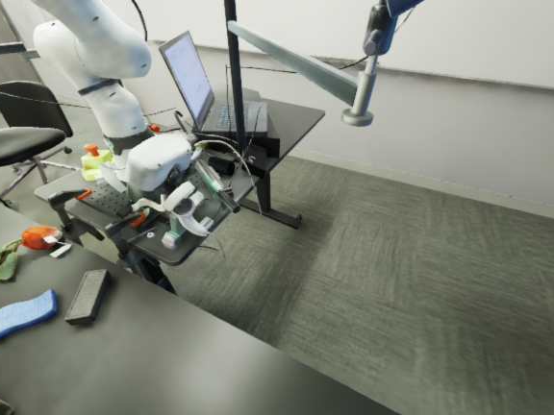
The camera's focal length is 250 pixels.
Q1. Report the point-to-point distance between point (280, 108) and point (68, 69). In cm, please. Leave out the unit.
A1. 102.5

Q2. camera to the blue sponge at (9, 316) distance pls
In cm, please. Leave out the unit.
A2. 55.6

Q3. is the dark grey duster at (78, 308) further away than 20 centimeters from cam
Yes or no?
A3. yes

